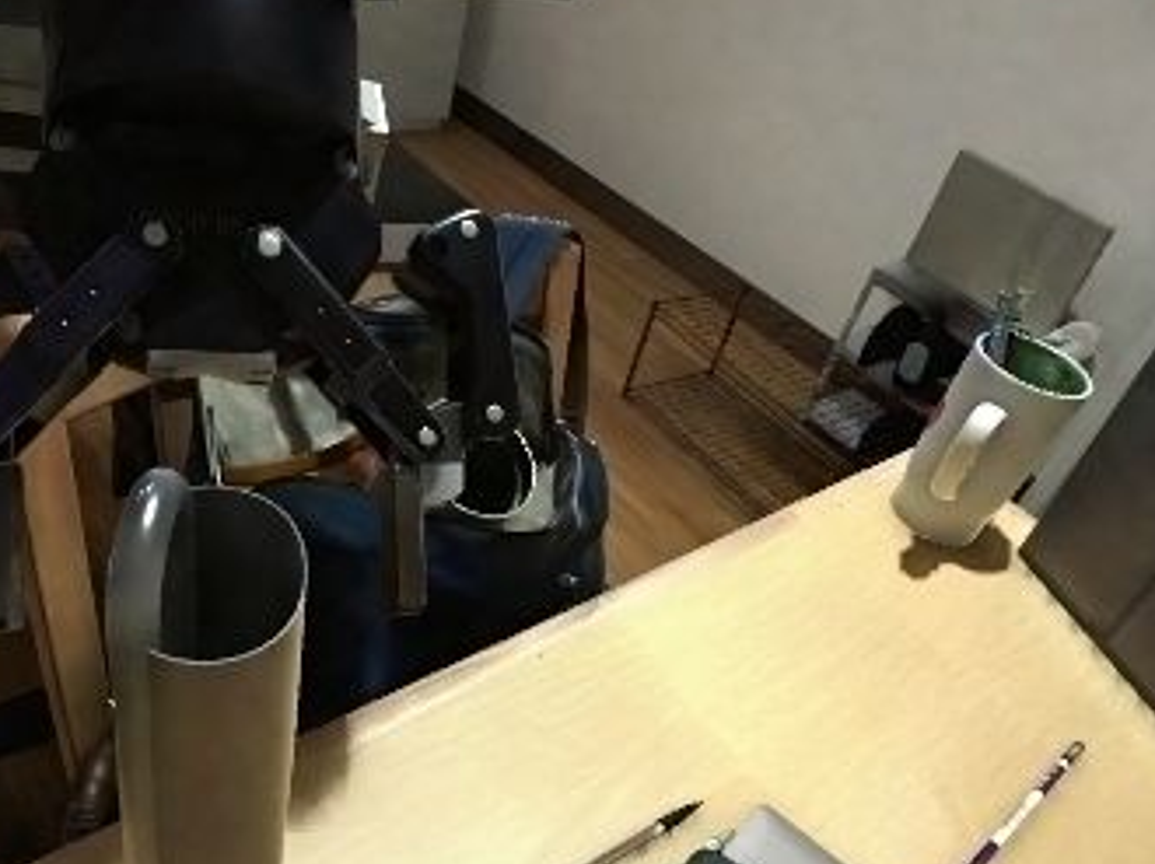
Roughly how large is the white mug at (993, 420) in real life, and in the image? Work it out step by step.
Actual size: about 16.9 cm
Edge pixels: (910, 531), (1049, 346)
Size in the image = sqrt((1049 - 910)^2 + (531 - 346)^2) = 231 px
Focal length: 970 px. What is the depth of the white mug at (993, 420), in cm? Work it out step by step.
Depth = focal length * actual size / size in the image = 970 * 16.9 / 231 = 71.0 cm
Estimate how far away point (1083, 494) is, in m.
0.716
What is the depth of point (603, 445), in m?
2.115
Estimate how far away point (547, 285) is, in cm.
81.0
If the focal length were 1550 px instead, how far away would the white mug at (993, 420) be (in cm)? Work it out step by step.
Depth = focal length * actual size / size in the image = 1550 * 16.9 / 231 = 113.4 cm
